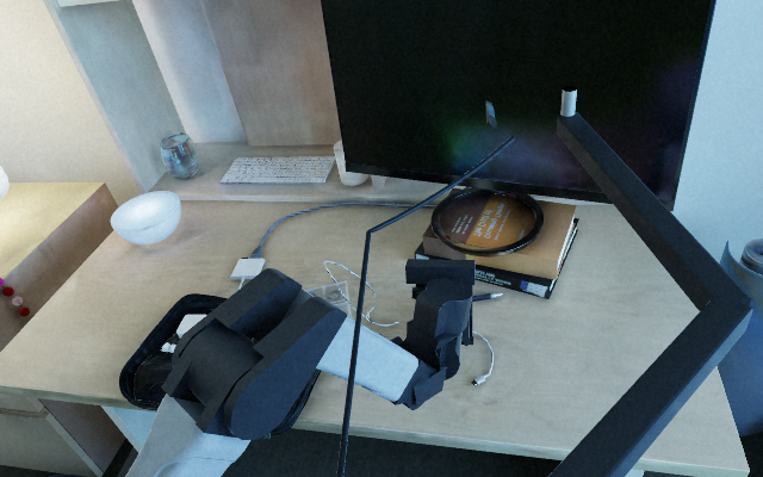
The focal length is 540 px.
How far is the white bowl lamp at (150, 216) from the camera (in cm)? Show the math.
Real size ≈ 14.4 cm
Edges: (118, 234), (180, 202)
Size in the image = √((180 − 118)² + (234 − 202)²) = 70 px
Depth = focal length × real size / size in the image = 540 × 14.4 / 70 = 111.1 cm
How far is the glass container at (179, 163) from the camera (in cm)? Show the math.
Real size ≈ 12.2 cm
Edges: (173, 134), (188, 178)
Size in the image = √((188 − 173)² + (178 − 134)²) = 46 px
Depth = focal length × real size / size in the image = 540 × 12.2 / 46 = 143.2 cm
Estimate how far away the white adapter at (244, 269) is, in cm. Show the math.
Real size ≈ 6.5 cm
Edges: (233, 278), (259, 258)
Size in the image = √((259 − 233)² + (278 − 258)²) = 33 px
Depth = focal length × real size / size in the image = 540 × 6.5 / 33 = 106.4 cm
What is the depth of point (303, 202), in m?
1.26
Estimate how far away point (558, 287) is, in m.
0.93
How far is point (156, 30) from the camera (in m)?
1.39
